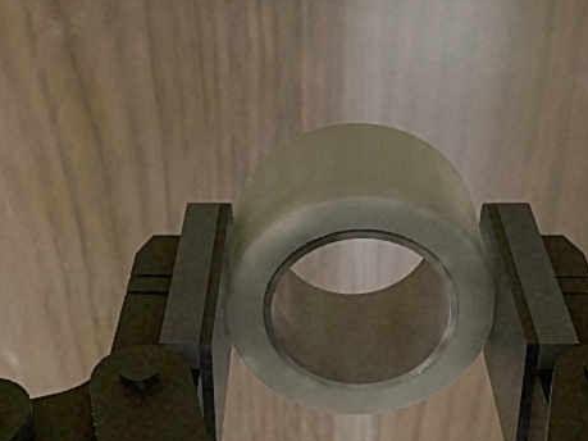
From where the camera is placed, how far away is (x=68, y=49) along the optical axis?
0.899ft

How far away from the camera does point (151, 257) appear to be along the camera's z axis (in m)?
0.17

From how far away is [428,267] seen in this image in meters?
0.18

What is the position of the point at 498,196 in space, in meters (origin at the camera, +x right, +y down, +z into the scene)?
(0.054, -0.006, 0.292)

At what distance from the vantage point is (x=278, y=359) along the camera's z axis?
169mm

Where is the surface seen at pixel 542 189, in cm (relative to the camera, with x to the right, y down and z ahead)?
(6.5, -0.8, 29.1)

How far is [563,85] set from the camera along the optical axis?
0.905 ft

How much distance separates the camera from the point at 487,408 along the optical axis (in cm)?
32.8

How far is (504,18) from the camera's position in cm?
26.7

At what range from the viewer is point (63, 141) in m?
0.29

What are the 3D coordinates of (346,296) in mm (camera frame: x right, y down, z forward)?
(9, 13, 190)

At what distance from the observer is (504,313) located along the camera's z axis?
15.6 centimetres
